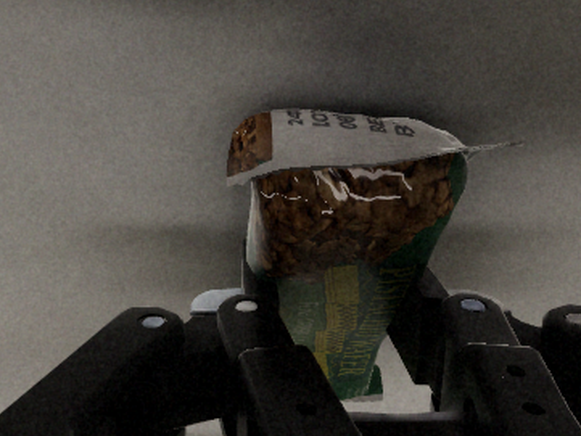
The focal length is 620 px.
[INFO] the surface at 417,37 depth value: 11.8 cm
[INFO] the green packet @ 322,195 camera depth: 12.3 cm
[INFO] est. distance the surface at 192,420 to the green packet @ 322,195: 5.0 cm
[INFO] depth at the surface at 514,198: 16.3 cm
